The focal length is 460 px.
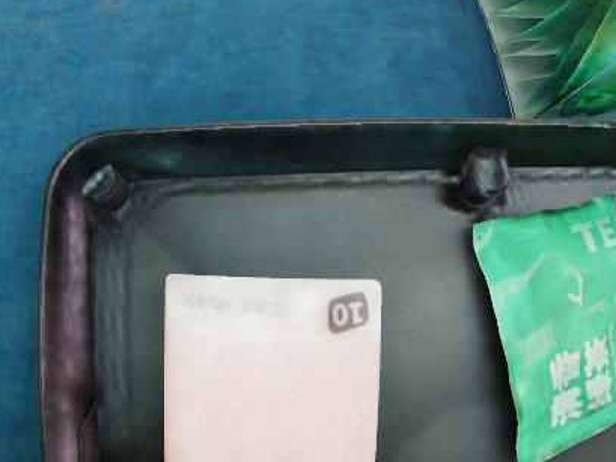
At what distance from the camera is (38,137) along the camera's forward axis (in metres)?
0.155

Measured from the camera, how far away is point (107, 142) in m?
0.122

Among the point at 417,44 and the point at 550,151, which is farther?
the point at 417,44

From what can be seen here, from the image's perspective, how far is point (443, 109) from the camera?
17.0 cm

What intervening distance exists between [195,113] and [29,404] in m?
0.123

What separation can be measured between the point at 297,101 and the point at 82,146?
80 millimetres

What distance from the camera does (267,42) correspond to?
6.68 inches

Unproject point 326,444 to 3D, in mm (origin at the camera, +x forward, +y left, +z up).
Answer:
(107, -5, -53)

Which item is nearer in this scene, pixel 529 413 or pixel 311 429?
pixel 311 429

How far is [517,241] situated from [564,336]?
0.038 meters

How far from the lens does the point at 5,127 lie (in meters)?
0.154

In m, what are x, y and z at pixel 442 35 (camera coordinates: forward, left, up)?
(0.177, -0.058, 0.081)

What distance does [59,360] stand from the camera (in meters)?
0.113

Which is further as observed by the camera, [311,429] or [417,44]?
[417,44]

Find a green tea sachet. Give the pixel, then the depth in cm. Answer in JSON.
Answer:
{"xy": [600, 289], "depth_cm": 14.7}

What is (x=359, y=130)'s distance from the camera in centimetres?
12.8

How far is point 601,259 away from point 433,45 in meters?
0.108

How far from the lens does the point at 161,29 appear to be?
0.168m
